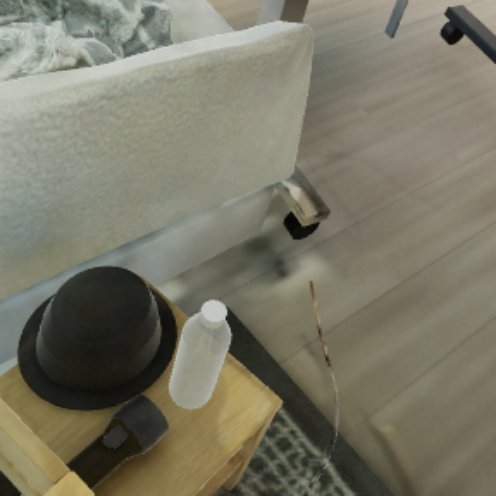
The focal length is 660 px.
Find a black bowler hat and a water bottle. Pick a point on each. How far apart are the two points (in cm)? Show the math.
Black bowler hat: pixel (99, 367), depth: about 84.2 cm
Water bottle: pixel (200, 360), depth: about 78.7 cm
Offset in the image plane: about 13.6 cm
Depth offset = 84.2 - 78.7 = 5.5 cm
Straight-line distance = sqrt(offset in the image plane^2 + depth offset^2) = sqrt(13.6^2 + 5.5^2) = 14.7 cm
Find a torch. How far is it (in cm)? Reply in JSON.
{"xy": [145, 419], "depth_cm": 80.5}
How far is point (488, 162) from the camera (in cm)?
190.6
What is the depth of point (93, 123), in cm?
87.6
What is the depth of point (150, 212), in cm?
110.7
